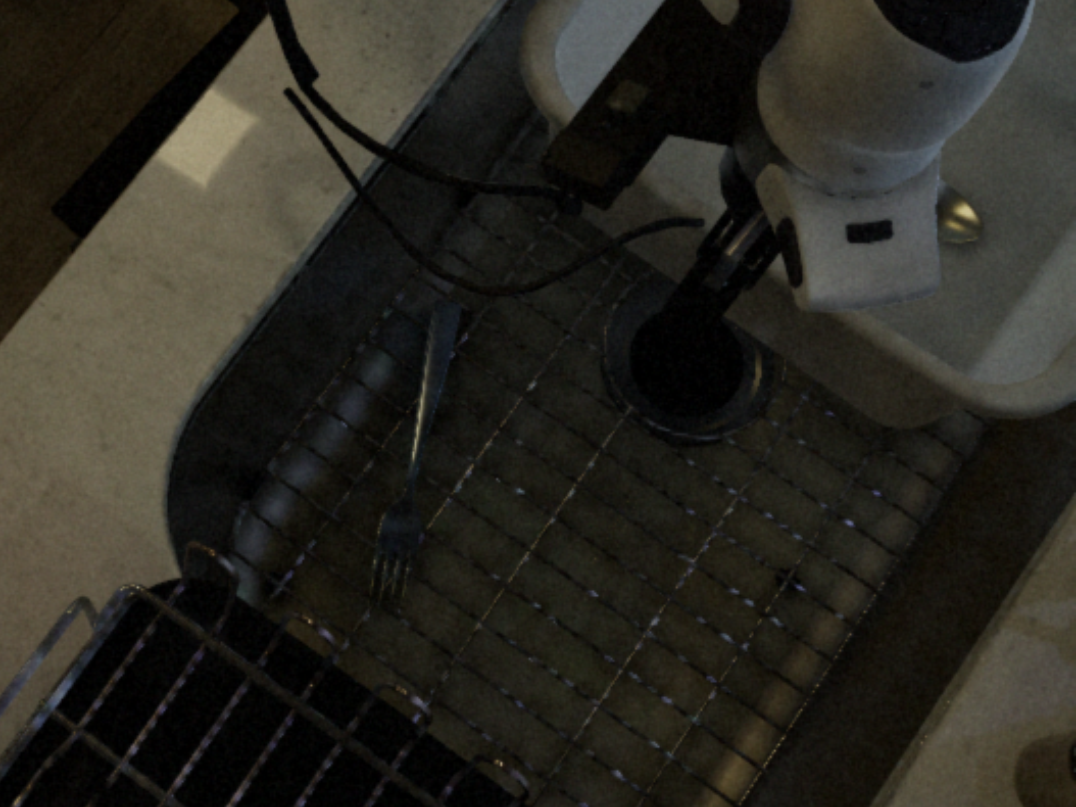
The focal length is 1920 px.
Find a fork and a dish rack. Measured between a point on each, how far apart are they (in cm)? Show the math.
Fork: at (437, 354), depth ≈ 122.3 cm
Dish rack: at (162, 734), depth ≈ 88.7 cm
Gap in the image plane ≈ 22.9 cm
Depth gap = 122.3 - 88.7 = 33.6 cm
Distance = √(gap in the image plane² + depth gap²) = √(22.9² + 33.6²) = 40.7 cm
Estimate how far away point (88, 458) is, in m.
0.984
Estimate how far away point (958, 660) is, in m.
1.057
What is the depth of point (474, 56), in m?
1.078
